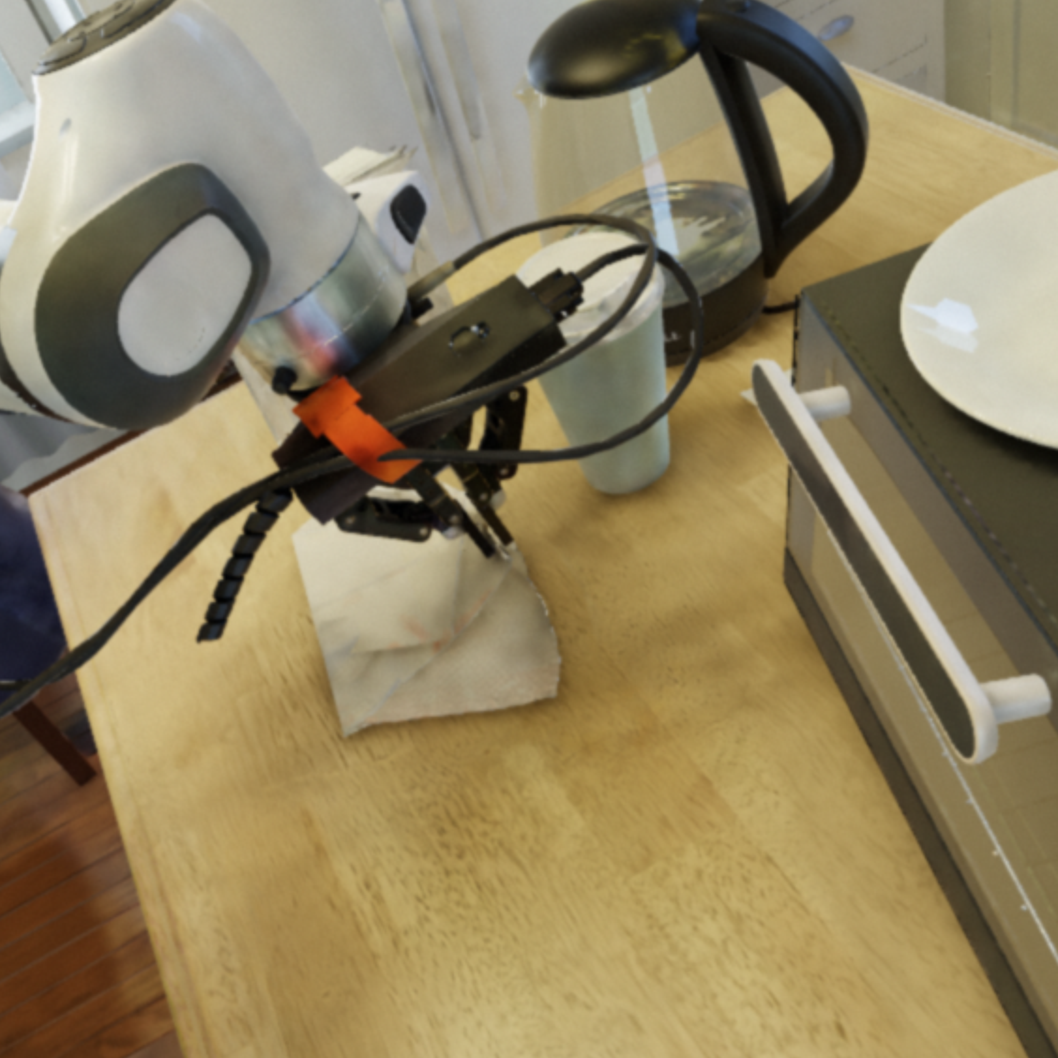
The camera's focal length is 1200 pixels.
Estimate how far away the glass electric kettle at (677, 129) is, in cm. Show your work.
Real span ~ 21.4 cm
Opposite edges: (544, 31), (815, 230)
Apparent span = sqrt((815 - 544)**2 + (230 - 31)**2) = 336 px
Distance = focal length * real span / apparent span = 1200 * 21.4 / 336 = 76.4 cm
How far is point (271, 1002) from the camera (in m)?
0.61
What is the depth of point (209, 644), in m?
0.80
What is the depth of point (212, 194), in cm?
48.4
